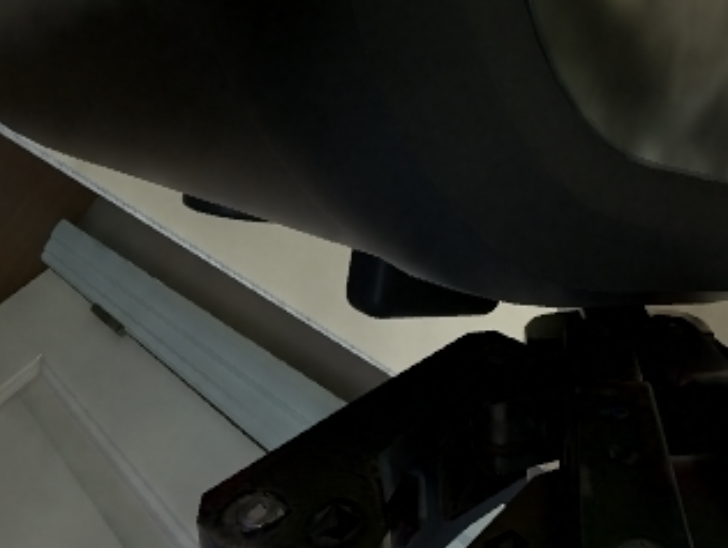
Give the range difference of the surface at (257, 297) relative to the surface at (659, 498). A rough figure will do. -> 67 cm
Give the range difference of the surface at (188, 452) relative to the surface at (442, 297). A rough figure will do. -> 52 cm
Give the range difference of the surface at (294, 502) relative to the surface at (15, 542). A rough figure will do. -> -59 cm
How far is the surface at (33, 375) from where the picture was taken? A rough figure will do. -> 91 cm
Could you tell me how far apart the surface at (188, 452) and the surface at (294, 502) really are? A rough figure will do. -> 60 cm
